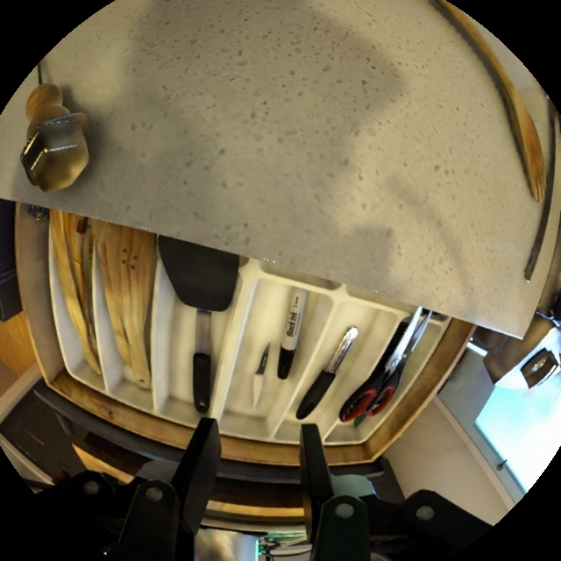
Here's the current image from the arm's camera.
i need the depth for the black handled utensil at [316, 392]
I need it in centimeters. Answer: It's about 30.5 cm away.
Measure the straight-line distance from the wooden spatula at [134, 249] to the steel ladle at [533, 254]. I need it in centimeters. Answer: My estimate is 38.8 cm.
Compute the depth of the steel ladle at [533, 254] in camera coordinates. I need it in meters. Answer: The depth is 0.109 m.
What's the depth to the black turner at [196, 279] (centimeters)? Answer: That's 22.2 cm.
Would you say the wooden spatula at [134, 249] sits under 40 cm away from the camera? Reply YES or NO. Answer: YES
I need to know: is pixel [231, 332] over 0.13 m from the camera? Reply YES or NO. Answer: YES
